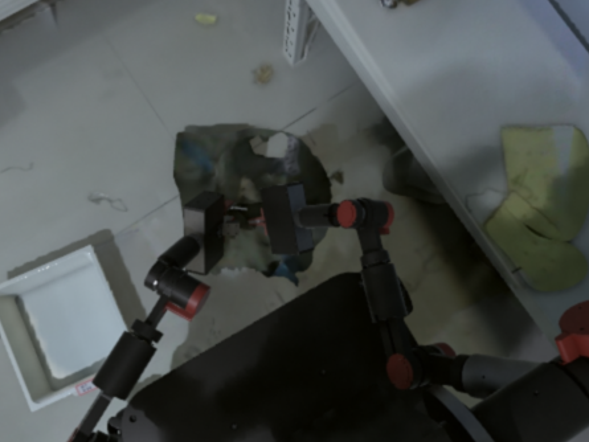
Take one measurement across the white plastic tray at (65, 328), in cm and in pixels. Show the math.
Physical span ≈ 30.2 cm
Edges: (36, 268), (88, 391)
Apparent span = √((88 - 36)² + (391 - 268)²) = 134 px
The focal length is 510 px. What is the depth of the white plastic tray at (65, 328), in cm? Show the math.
Depth = focal length · physical span / apparent span = 510 · 30.2 / 134 = 114.9 cm
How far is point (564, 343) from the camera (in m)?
0.565
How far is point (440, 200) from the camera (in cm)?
127.5
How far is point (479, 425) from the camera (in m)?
0.506
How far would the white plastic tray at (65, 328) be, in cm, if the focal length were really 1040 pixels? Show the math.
Depth = focal length · physical span / apparent span = 1040 · 30.2 / 134 = 234.4 cm
